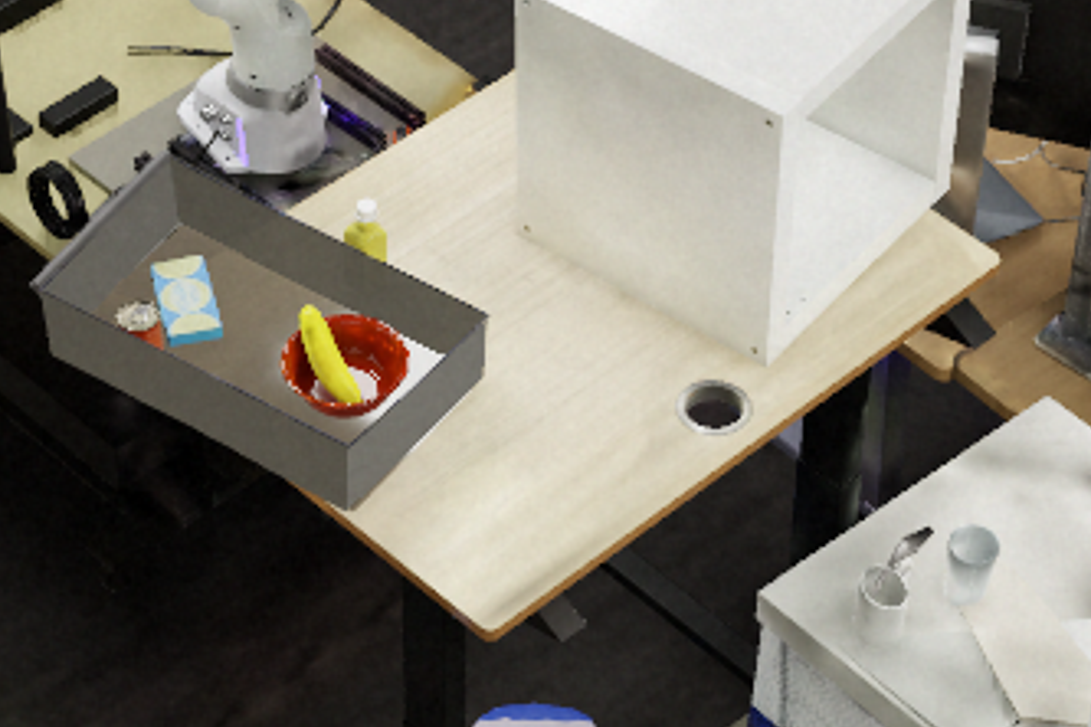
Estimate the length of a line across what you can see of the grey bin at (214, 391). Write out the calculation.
Physical size ~ 51.9 cm
Edge pixels: (81, 232), (438, 424)
Size in pixels = sqrt((438 - 81)**2 + (424 - 232)**2) = 405 px
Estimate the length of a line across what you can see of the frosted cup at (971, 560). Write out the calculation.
Physical size ~ 9.6 cm
Edge pixels: (968, 605), (975, 524)
Size in pixels = sqrt((975 - 968)**2 + (605 - 524)**2) = 81 px
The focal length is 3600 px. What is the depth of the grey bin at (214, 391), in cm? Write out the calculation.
Depth = focal length * physical size / size in pixels = 3600 * 51.9 / 405 = 461.3 cm
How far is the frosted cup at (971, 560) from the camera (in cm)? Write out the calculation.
Depth = focal length * physical size / size in pixels = 3600 * 9.6 / 81 = 426.7 cm
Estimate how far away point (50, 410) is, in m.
5.630
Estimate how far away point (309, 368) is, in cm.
446.7
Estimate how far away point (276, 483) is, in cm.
574.8
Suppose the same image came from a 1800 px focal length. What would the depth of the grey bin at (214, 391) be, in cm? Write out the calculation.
Depth = focal length * physical size / size in pixels = 1800 * 51.9 / 405 = 230.7 cm
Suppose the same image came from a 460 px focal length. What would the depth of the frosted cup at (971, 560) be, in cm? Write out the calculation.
Depth = focal length * physical size / size in pixels = 460 * 9.6 / 81 = 54.5 cm
